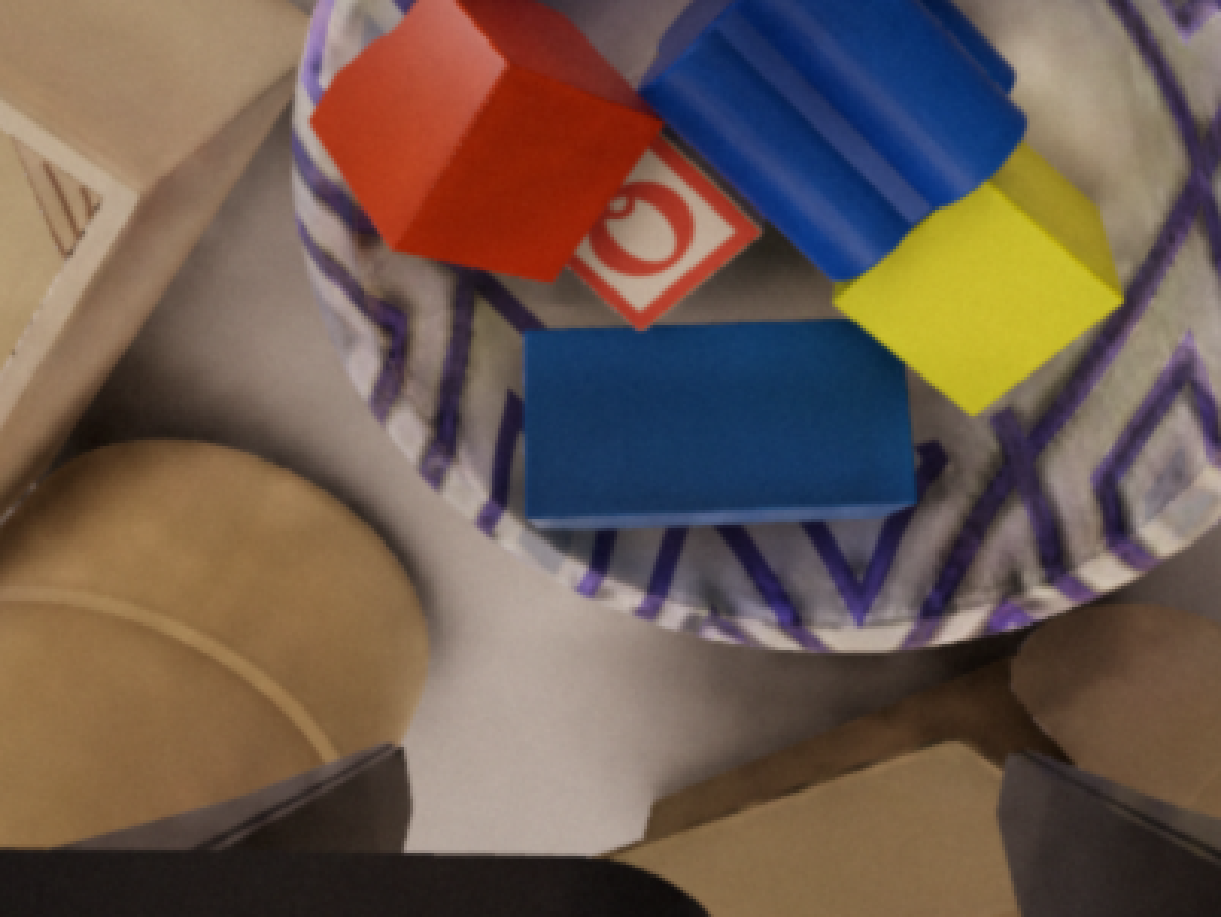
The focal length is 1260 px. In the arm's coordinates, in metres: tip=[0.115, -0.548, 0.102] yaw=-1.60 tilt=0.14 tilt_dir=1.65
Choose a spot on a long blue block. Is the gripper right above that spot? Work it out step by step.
Long blue block: at (645, 420)
Spot straight below the gripper: (747, 514)
Gap right in the picture ≈ -0.016 m
Gap up in the picture ≈ 0.015 m
Picture right, in the arm's axes = (cos(yaw), sin(yaw)) = (cos(-1.60), sin(-1.60)) = (-0.029, -1.000)
Picture up, in the arm's axes = (-sin(yaw), cos(yaw)) = (1.000, -0.029)
Move = gap right × picture right + gap up × picture up = -0.016 × (-0.029, -1.000) + 0.015 × (1.000, -0.029) = (0.015, 0.016) m
New position = tip + move = (0.115, -0.548) + (0.015, 0.016) = (0.130, -0.532) m
Distance to move = √(0.015² + 0.016²) = 0.022 m
Lined up (within 0.02 m)? 0.022 ≥ 0.02, so no
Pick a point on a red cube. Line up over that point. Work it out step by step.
Red cube: at (484, 165)
Spot straight below the gripper: (747, 514)
Gap right in the picture ≈ -0.033 m
Gap up in the picture ≈ 0.063 m
Picture right, in the arm's axes = (cos(yaw), sin(yaw)) = (cos(-1.60), sin(-1.60)) = (-0.029, -1.000)
Picture up, in the arm's axes = (-sin(yaw), cos(yaw)) = (1.000, -0.029)
Move = gap right × picture right + gap up × picture up = -0.033 × (-0.029, -1.000) + 0.063 × (1.000, -0.029) = (0.064, 0.031) m
New position = tip + move = (0.115, -0.548) + (0.064, 0.031) = (0.179, -0.517) m
Distance to move = √(0.064² + 0.031²) = 0.071 m
Lined up to begin with (within 0.02 m)? 0.071 ≥ 0.02, so no
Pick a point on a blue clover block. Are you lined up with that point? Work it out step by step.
Blue clover block: at (809, 31)
Spot straight below the gripper: (747, 514)
Gap right in the picture ≈ 0.006 m
Gap up in the picture ≈ 0.076 m
Picture right, in the arm's axes = (cos(yaw), sin(yaw)) = (cos(-1.60), sin(-1.60)) = (-0.029, -1.000)
Picture up, in the arm's axes = (-sin(yaw), cos(yaw)) = (1.000, -0.029)
Move = gap right × picture right + gap up × picture up = 0.006 × (-0.029, -1.000) + 0.076 × (1.000, -0.029) = (0.076, -0.008) m
New position = tip + move = (0.115, -0.548) + (0.076, -0.008) = (0.191, -0.556) m
Distance to move = √(0.076² + (-0.008)²) = 0.076 m
Lined up (within 0.02 m)? 0.076 ≥ 0.02, so no
